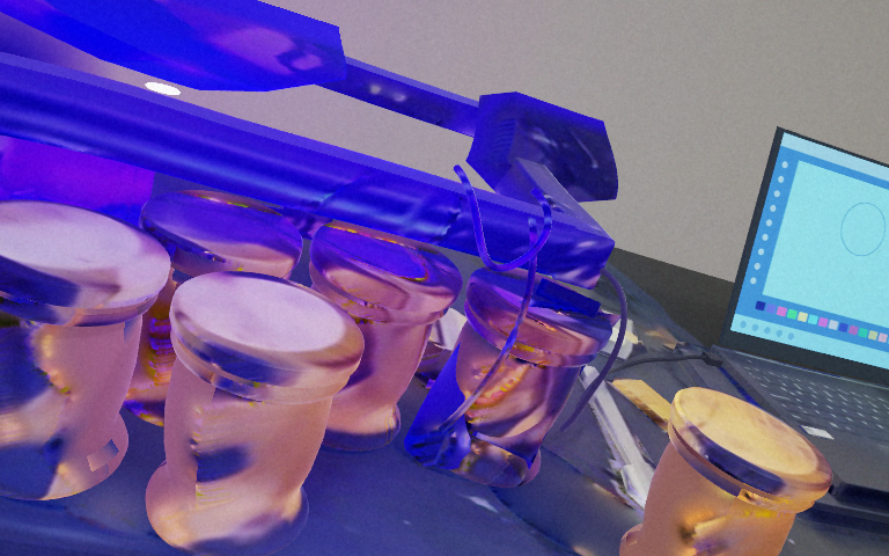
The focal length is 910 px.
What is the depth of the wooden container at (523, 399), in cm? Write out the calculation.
True size ≈ 11.8 cm
Opposite edges: (479, 483), (571, 311)
Size in pixels = √((571 - 479)² + (483 - 311)²) = 195 px
Depth = focal length × true size / size in pixels = 910 × 11.8 / 195 = 55.1 cm
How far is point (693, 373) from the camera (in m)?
0.84
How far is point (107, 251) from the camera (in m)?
0.43
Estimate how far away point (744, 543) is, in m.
0.49
